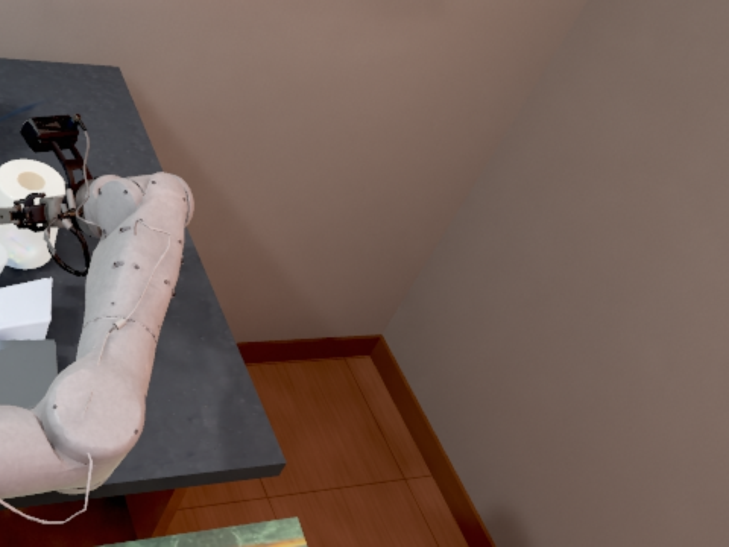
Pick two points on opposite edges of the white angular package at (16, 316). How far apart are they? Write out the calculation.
True span ≈ 7.9 cm
Endpoints: (16, 284), (16, 339)
Apparent span = 339 − 284 = 55 px
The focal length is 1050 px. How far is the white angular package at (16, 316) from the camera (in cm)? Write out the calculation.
Depth = focal length × true span ÷ apparent span = 1050 × 7.9 ÷ 55 = 150.8 cm
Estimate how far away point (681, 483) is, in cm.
214.7
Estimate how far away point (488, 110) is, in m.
2.507
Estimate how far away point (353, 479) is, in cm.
277.0
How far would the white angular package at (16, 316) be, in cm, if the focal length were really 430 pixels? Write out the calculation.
Depth = focal length × true span ÷ apparent span = 430 × 7.9 ÷ 55 = 61.8 cm
